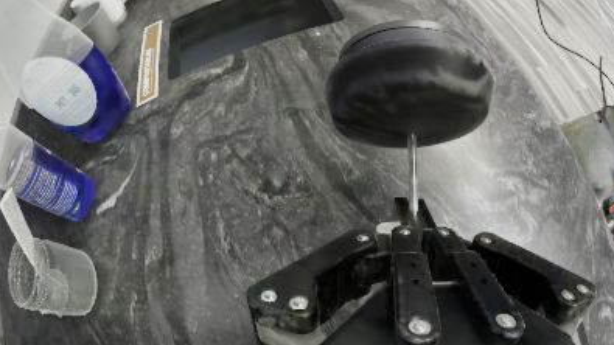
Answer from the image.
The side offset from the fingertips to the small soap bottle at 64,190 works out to 32.6 centimetres left.
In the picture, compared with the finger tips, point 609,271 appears lower.
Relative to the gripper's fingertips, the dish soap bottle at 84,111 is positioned 33.4 centimetres left, 7.2 centimetres up and 9.2 centimetres forward.
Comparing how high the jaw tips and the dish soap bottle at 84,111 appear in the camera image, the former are lower.
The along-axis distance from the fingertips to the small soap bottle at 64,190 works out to 3.2 centimetres.
